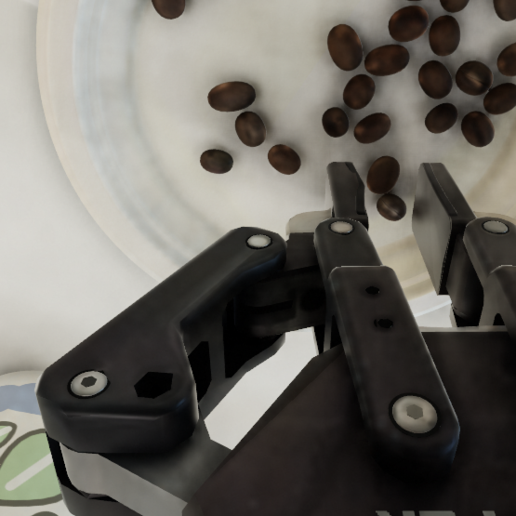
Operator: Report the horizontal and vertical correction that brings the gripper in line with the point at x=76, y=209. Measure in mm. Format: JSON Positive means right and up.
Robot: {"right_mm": -94, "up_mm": -10}
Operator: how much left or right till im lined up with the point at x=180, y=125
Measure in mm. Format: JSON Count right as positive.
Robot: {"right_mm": -58}
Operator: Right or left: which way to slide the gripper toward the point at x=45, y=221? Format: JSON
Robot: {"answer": "left"}
